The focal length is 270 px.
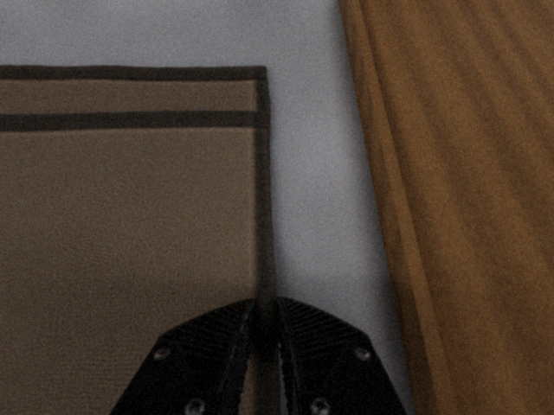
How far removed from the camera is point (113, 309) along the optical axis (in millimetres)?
151

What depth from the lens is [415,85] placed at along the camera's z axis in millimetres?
221

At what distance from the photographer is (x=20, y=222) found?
0.173 metres

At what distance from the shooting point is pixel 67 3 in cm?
28.0

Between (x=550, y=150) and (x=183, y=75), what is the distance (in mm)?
288

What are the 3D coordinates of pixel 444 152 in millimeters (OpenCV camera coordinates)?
(120, -39, 193)

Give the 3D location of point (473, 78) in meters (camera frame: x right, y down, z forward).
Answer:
(0.163, -0.107, 0.225)

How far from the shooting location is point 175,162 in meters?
0.193

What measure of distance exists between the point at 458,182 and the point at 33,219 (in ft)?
0.921

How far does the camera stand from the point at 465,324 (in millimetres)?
146

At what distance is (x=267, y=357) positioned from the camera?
0.122m

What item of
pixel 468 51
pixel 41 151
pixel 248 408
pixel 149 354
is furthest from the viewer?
pixel 468 51

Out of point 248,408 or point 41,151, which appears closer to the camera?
point 248,408

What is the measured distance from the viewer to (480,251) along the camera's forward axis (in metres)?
0.163

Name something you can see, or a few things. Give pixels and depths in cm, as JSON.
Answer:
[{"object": "wooden tray wall", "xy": [415, 321], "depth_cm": 13.6}]

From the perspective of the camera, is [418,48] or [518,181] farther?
[418,48]

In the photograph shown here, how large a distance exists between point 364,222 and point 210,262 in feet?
0.334

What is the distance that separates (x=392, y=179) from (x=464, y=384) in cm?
11.2
